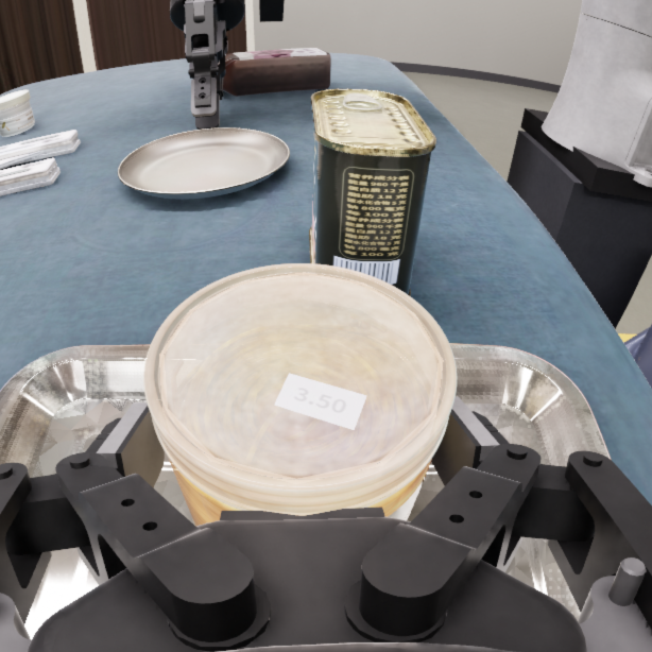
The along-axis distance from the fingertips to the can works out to eight centimetres.
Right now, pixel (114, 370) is ten centimetres from the gripper tips.
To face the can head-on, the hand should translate three centimetres right and six centimetres up.
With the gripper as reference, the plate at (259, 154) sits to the left.
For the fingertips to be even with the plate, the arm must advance twenty-nine centimetres.
